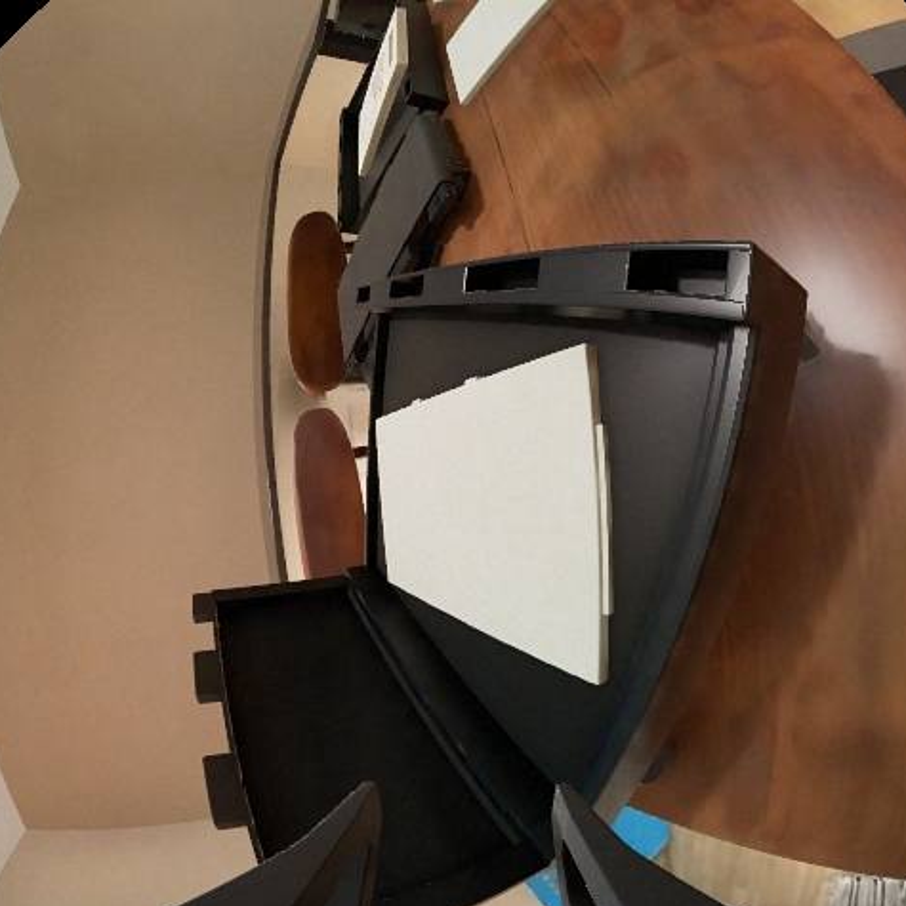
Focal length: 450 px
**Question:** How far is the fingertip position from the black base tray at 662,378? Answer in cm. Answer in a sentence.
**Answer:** The separation between the fingertips and the black base tray at 662,378 measures 16.4 centimeters.

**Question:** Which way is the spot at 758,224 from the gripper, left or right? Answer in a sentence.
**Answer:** With respect to the fingers, the spot at 758,224 is located on the right.

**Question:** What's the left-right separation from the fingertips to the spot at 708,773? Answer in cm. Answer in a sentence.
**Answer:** Lining my fingers up with the spot at 708,773 takes a sideways move of 16.1 centimeters right.

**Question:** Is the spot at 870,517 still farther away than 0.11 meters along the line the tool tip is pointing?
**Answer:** no

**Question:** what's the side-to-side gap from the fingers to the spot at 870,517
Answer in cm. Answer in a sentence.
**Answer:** Centering the tool tip on the spot at 870,517 calls for a sideways translation of 19.1 centimeters right.

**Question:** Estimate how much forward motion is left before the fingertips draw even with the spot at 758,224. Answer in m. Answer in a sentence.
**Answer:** The forward distance from the fingertips along the gripper's axis to the spot at 758,224 is 0.123 meters.

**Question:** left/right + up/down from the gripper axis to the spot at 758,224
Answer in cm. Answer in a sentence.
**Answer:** To center the spot at 758,224 on the tool axis, the gripper moves 15.8 centimeters right and 20.8 centimeters up.

